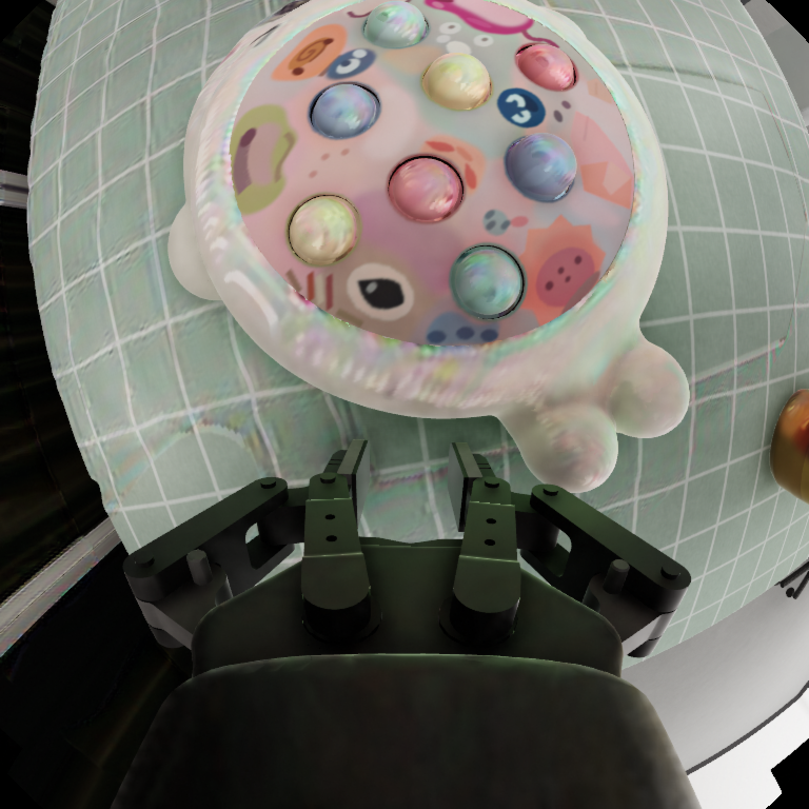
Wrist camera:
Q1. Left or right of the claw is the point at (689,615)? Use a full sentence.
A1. The side of the gripper that the point at (689,615) is on is the right.

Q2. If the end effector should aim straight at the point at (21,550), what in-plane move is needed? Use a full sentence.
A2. The lateral and vertical move bringing the gripper in line with the point at (21,550) is 40.1 cm to the left and 13.8 cm down.

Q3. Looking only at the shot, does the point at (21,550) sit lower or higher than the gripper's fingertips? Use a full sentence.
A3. In the shot, the point at (21,550) appears lower than the gripper's fingertips.

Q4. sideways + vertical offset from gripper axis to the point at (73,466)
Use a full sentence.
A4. The sideways and vertical offset from the gripper's axis to the point at (73,466) is 40.9 cm to the left and 9.1 cm down.

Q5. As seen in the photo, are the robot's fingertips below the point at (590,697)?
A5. No.

